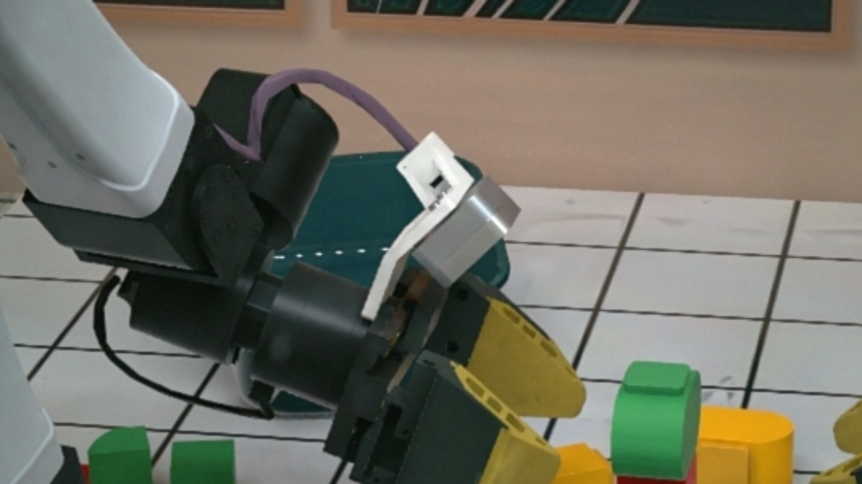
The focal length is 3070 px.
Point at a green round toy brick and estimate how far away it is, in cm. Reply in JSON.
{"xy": [662, 412], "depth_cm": 134.8}
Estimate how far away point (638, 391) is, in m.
1.357
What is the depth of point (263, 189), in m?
1.384
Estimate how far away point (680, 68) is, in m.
1.941
